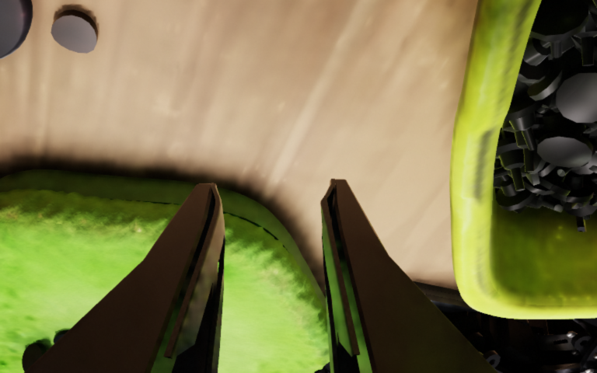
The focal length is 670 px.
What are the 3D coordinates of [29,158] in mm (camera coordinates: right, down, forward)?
(-104, -11, 257)

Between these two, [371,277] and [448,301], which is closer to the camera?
[371,277]

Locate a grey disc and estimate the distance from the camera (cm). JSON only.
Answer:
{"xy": [85, 36], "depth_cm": 20.9}

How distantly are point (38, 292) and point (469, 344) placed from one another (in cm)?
22.5

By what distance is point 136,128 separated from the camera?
0.807ft

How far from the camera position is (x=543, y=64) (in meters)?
0.19

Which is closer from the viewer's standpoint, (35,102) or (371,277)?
(371,277)

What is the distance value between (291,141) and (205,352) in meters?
0.13

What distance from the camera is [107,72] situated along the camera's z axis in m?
0.23

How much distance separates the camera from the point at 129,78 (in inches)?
8.97

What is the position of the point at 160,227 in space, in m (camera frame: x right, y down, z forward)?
(-0.052, 0.015, 0.252)

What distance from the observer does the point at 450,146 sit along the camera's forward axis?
0.26 m

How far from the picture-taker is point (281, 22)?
21.1 cm

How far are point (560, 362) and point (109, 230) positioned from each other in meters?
0.24

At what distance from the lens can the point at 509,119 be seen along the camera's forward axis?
19.9cm

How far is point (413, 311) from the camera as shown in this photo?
10.0cm

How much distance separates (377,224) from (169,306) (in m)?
0.20

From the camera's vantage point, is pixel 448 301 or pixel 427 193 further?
pixel 448 301
